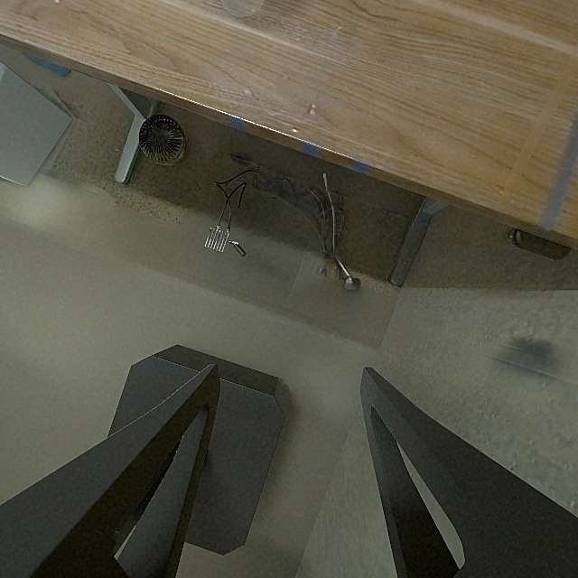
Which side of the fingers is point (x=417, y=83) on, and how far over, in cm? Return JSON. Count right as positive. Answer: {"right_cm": 15.3}
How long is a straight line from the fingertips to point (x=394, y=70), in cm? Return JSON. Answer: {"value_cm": 39.3}
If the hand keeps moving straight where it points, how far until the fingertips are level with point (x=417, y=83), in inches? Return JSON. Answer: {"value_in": 12.5}
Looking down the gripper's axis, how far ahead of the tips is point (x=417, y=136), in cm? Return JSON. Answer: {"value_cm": 28.6}
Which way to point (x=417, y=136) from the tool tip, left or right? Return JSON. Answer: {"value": "right"}
